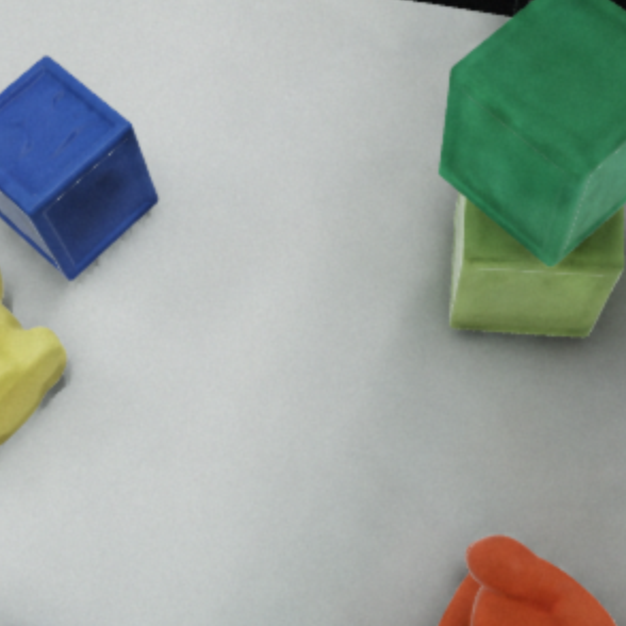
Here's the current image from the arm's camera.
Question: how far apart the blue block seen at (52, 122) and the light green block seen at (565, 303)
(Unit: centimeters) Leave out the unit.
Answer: 20.9

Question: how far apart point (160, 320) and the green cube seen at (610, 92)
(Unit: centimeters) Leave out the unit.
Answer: 19.1

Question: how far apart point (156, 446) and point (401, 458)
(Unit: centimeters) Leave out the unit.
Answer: 9.7

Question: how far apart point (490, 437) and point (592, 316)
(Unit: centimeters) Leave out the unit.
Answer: 5.9

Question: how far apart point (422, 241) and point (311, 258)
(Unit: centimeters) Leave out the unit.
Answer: 4.7

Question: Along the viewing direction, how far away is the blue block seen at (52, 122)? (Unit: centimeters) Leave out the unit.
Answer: 36.2

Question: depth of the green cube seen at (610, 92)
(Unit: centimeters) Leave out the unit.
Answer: 28.6

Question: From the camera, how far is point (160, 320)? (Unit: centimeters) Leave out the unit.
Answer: 38.0

